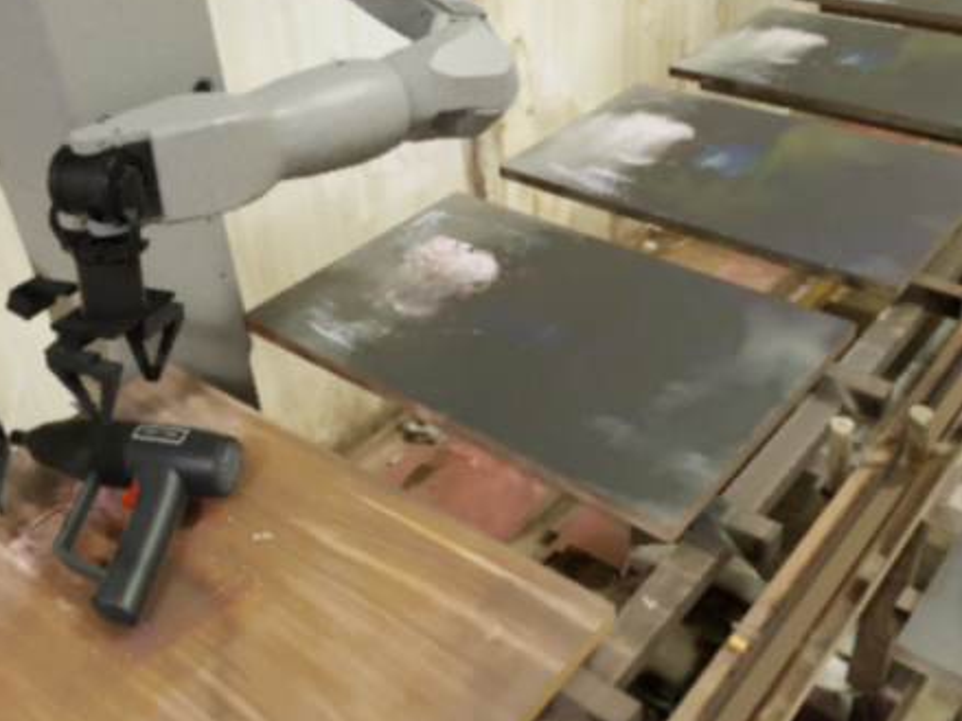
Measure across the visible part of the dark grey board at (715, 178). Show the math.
Real span ≈ 62.2 cm
Edges: (543, 140), (952, 232)
Apparent span = √((952 - 543)² + (232 - 140)²) = 419 px
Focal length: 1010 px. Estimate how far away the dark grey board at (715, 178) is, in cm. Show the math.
Depth = focal length × real span / apparent span = 1010 × 62.2 / 419 = 149.9 cm
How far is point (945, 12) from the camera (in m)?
2.02
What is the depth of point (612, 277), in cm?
128.7
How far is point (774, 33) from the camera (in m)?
1.98
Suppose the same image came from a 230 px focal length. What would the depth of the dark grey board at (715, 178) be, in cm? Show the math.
Depth = focal length × real span / apparent span = 230 × 62.2 / 419 = 34.1 cm
